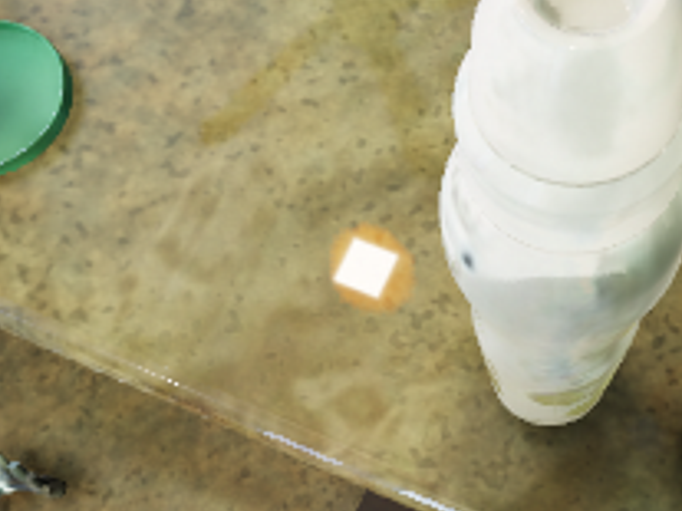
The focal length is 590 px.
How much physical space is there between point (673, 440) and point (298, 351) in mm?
177

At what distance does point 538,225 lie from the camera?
90 mm

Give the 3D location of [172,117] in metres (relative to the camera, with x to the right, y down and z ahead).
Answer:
(-0.073, -0.061, 0.362)

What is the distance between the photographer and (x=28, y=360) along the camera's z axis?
533 mm

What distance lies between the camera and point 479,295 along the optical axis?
117 millimetres

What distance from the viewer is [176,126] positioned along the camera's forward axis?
35.9cm

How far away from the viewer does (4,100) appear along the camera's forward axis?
0.390 meters

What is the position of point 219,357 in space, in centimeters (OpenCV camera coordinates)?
(-5.1, 5.2, 30.0)

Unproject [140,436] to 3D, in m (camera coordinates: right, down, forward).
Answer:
(-0.138, 0.141, 0.481)

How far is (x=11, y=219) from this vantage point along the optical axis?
14.27 inches

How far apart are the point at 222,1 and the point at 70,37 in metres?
0.080

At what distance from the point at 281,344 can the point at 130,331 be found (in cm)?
7.2

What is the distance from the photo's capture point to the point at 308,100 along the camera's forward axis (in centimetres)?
34.4

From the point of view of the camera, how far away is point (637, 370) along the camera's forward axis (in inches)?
9.26

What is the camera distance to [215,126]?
352 mm
